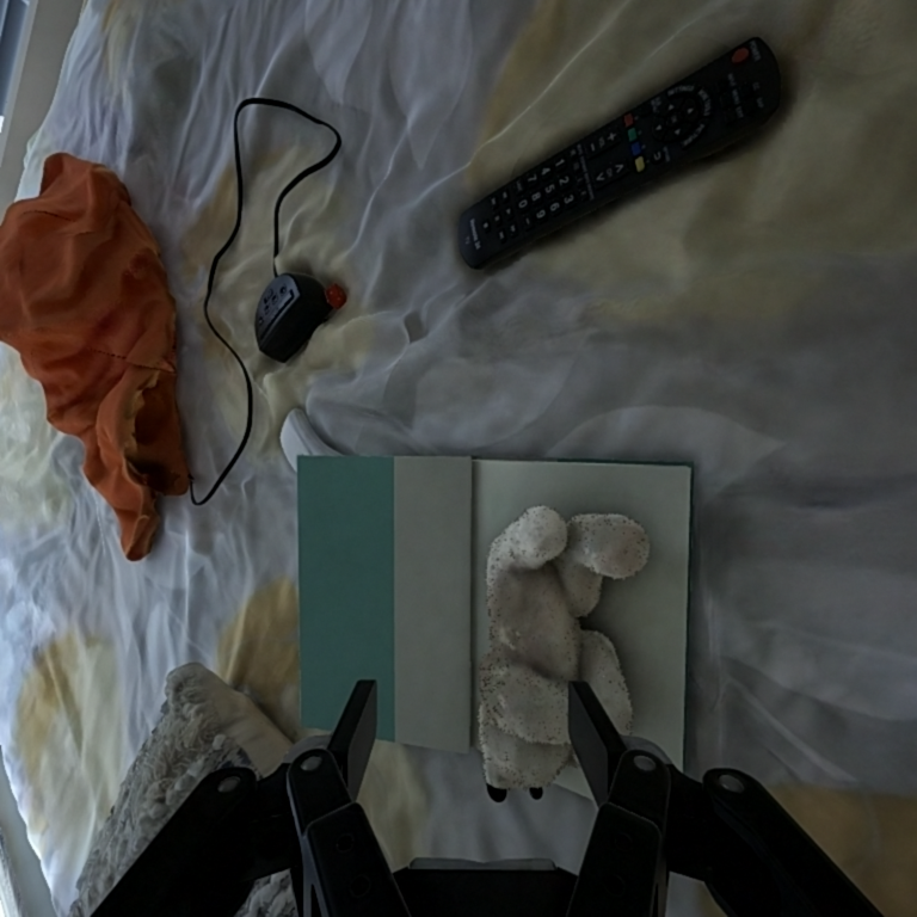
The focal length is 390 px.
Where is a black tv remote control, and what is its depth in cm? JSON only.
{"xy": [670, 115], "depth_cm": 24.9}
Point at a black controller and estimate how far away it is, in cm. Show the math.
Location: (279, 315)
Edge pixels: (259, 348), (316, 278)
Apparent size = √((316 - 259)² + (348 - 278)²) = 90 px
True size ≈ 9.9 cm
Distance from the camera = focal length · true size / apparent size = 390 · 9.9 / 90 = 42.9 cm
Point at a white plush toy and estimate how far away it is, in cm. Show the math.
Location: (531, 594)
Edge pixels: (546, 786), (572, 517)
Apparent size = √((572 - 546)² + (786 - 517)²) = 270 px
True size ≈ 16.6 cm
Distance from the camera = focal length · true size / apparent size = 390 · 16.6 / 270 = 24.0 cm
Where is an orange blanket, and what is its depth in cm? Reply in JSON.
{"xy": [97, 258], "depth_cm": 49.0}
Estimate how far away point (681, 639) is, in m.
0.241
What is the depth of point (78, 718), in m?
0.679
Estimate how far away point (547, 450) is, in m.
0.312
